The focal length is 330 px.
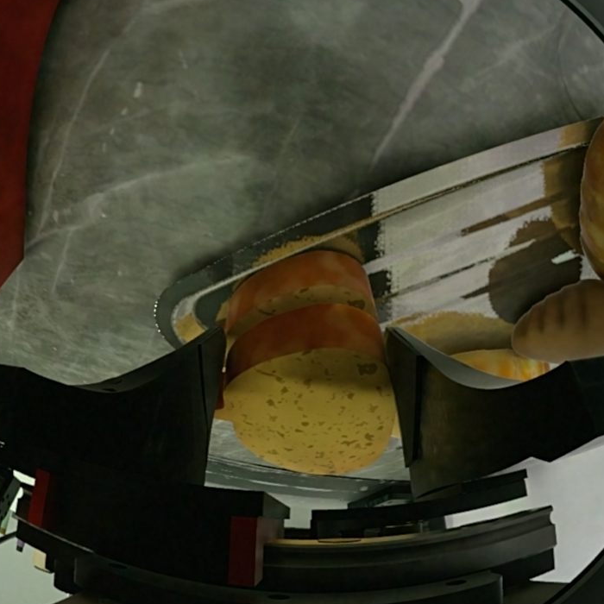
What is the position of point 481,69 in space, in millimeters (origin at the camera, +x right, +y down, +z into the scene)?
(71, -92, 93)

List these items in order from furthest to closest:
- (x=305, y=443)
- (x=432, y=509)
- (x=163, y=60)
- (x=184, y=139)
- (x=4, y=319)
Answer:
(x=4, y=319) > (x=305, y=443) > (x=184, y=139) > (x=163, y=60) > (x=432, y=509)

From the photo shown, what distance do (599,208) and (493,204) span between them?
0.182ft

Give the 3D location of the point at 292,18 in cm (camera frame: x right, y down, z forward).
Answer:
(-0.4, -10.1, 8.6)

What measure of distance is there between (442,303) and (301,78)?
13.8 cm

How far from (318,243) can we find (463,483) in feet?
0.38

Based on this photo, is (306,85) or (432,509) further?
(306,85)

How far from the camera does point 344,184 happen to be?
13.2cm

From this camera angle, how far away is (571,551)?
1.115ft

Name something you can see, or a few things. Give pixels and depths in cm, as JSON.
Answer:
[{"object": "bread slice", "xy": [286, 391], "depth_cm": 13.7}]

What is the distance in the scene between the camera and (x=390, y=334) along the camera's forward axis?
0.446 ft

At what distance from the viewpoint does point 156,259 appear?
0.16m

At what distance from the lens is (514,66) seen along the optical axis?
9.0cm

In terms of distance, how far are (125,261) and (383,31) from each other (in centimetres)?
16.1

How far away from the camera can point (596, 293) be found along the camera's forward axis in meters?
0.12

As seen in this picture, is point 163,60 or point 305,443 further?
point 305,443

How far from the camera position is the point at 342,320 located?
0.13 m

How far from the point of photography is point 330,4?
0.08 meters
